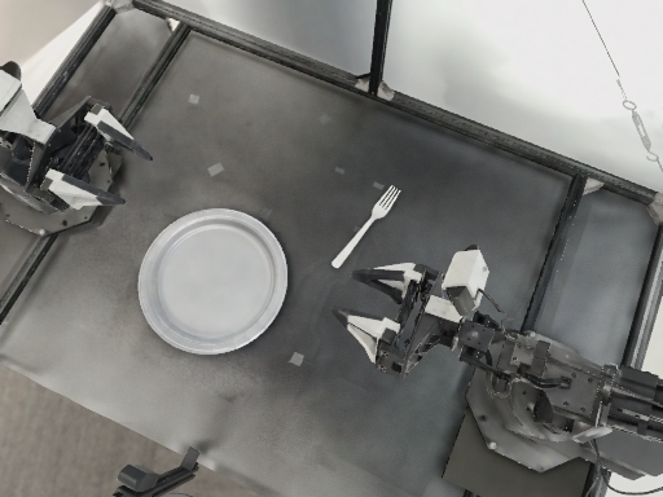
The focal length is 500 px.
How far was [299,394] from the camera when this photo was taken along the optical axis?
851 mm

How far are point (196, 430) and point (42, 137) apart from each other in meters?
0.51

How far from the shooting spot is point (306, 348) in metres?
0.87

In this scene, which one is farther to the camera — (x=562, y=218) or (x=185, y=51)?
(x=185, y=51)

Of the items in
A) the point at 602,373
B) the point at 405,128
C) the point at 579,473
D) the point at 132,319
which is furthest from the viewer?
the point at 405,128

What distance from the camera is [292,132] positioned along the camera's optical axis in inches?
39.13

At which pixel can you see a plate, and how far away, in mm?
[203,254], 923 mm

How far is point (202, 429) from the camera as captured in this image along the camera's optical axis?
0.84 meters

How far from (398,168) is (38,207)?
0.66 meters

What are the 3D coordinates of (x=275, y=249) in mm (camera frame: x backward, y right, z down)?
(-904, -101, 1)

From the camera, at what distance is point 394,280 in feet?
2.13

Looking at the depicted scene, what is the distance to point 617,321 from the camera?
2.877ft

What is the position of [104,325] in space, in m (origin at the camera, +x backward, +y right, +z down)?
(-0.891, -0.402, 0.136)

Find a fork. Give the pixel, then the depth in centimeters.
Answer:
(380, 212), 93.8 centimeters

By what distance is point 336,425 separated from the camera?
0.84 meters

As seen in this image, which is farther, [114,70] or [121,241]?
[114,70]

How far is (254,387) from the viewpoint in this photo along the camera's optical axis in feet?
2.81

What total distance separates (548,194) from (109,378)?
0.86m
